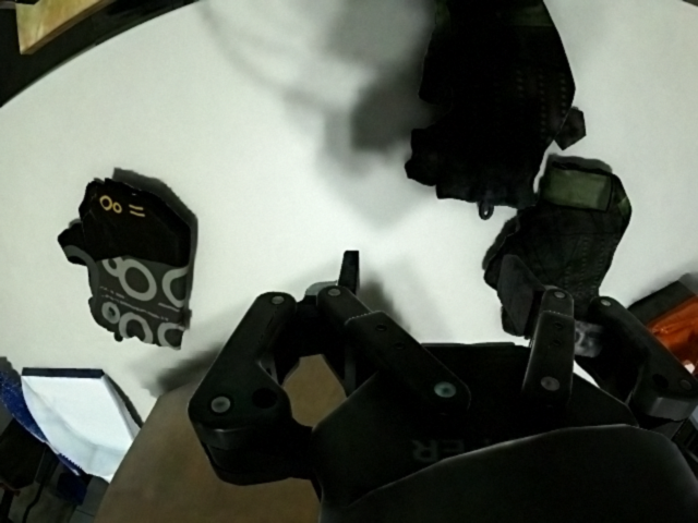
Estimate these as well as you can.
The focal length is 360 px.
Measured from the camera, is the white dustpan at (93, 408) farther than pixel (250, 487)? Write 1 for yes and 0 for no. 1
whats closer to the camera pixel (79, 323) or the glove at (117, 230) the glove at (117, 230)
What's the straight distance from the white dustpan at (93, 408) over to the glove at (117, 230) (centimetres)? 35.3 cm
